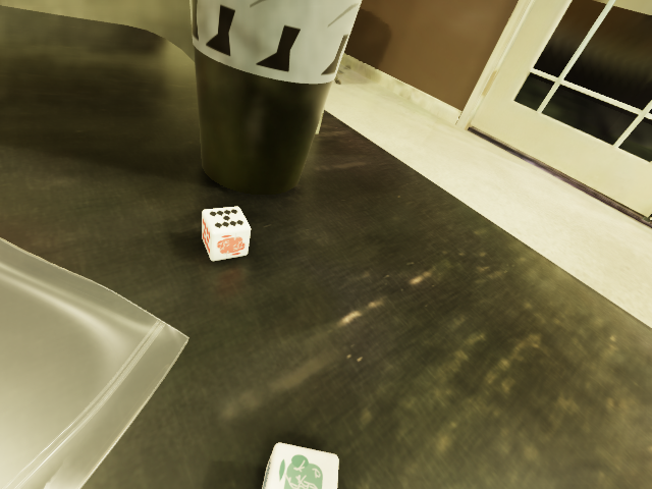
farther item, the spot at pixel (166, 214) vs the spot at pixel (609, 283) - The spot at pixel (609, 283).
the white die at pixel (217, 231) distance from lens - 13 cm.
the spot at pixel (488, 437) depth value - 11 cm.
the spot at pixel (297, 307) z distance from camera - 13 cm.
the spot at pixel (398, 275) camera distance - 16 cm.
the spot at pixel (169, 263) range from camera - 13 cm.
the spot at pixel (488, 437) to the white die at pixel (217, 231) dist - 12 cm.
